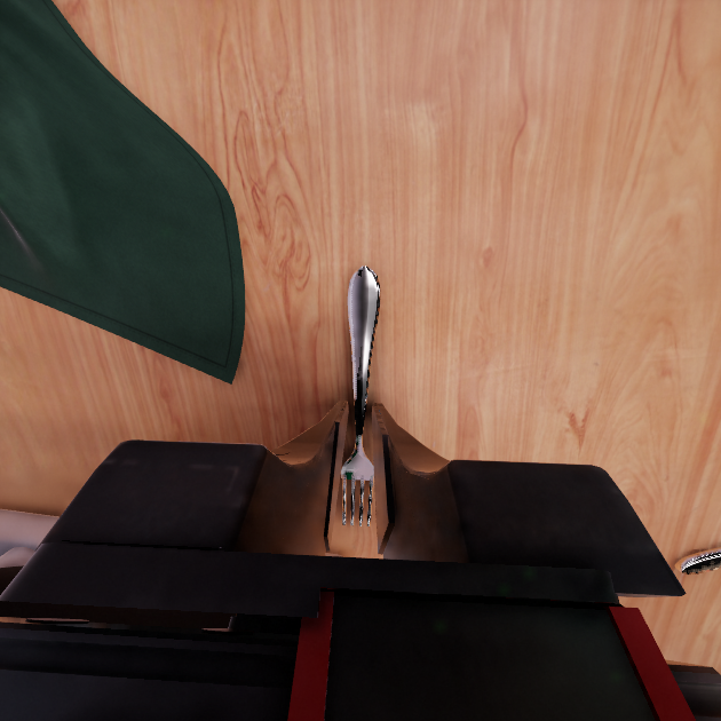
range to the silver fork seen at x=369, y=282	13 cm
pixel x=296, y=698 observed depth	2 cm
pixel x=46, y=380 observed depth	15 cm
